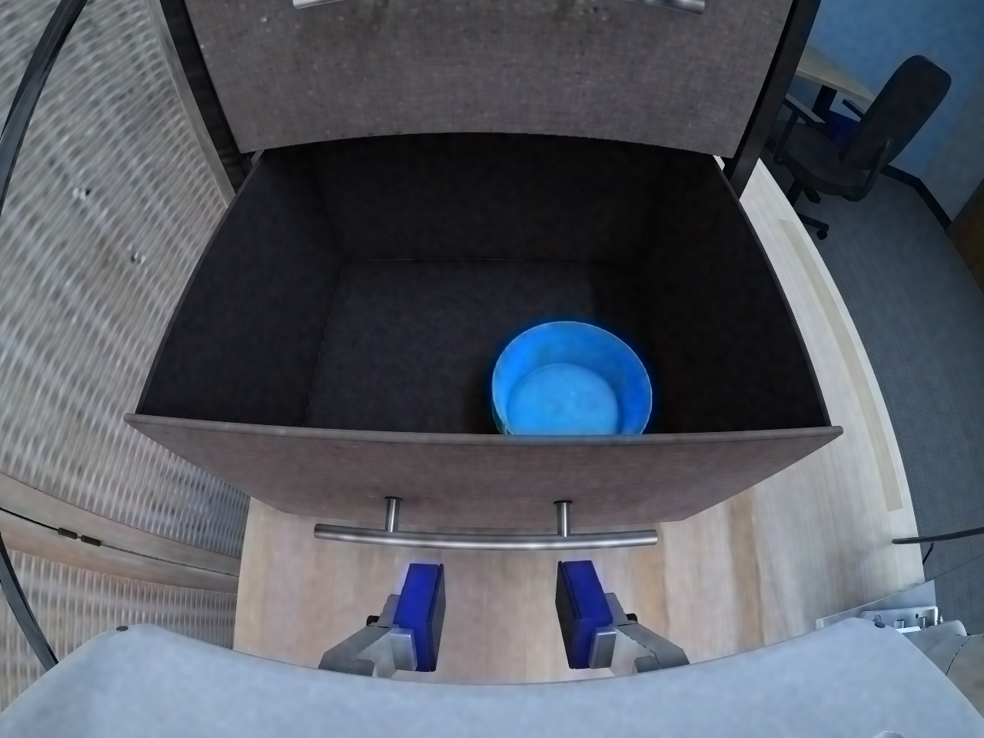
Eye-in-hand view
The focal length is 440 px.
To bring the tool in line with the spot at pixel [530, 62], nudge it right.
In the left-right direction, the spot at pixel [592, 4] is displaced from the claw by 0.049 meters to the right.
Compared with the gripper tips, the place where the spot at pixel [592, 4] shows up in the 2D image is higher.
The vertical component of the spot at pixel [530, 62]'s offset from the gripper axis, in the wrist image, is 0.240 meters up.
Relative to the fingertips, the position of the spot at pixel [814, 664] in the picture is lower.
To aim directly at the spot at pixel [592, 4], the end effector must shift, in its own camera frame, up.
